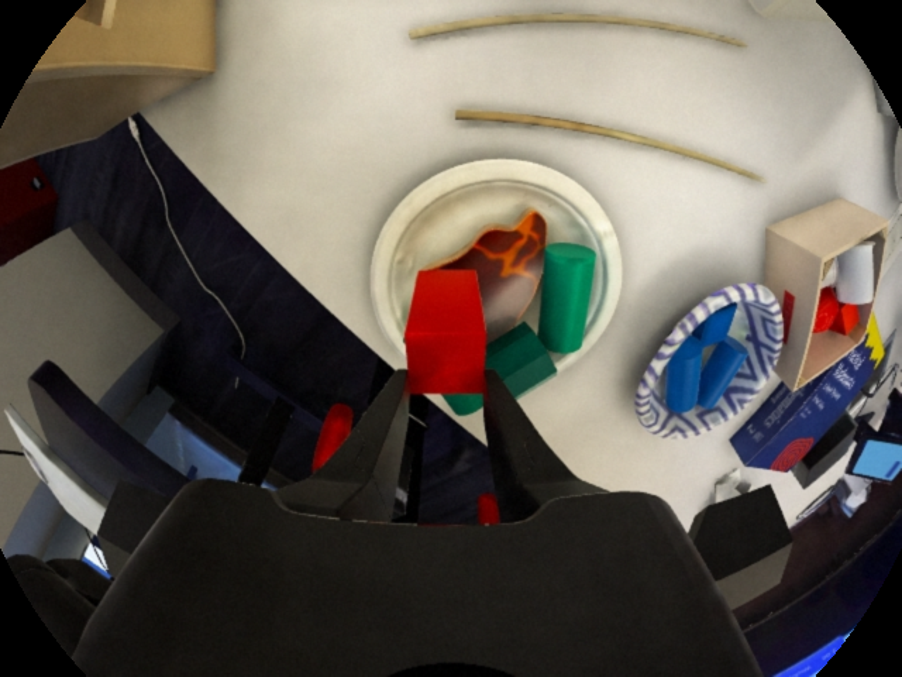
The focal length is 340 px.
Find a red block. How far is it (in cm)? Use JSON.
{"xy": [439, 305], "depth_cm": 13.7}
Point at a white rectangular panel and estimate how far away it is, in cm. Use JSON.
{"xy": [96, 497], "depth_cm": 12.2}
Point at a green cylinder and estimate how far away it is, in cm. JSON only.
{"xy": [561, 329], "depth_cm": 18.9}
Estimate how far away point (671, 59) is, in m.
0.12
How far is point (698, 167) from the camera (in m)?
0.16
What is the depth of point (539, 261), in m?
0.19
